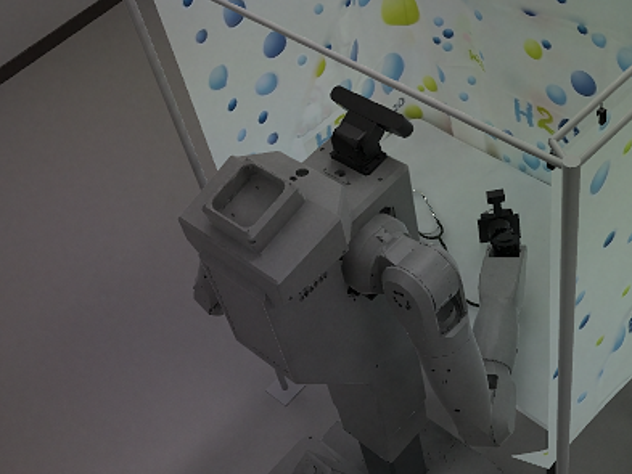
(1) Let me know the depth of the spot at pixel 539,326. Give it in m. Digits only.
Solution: 2.2
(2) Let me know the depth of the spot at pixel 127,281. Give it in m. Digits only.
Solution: 3.5
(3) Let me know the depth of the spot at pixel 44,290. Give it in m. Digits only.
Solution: 3.6
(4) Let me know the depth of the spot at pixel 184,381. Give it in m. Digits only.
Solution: 3.2
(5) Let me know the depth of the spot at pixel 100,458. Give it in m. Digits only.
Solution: 3.0
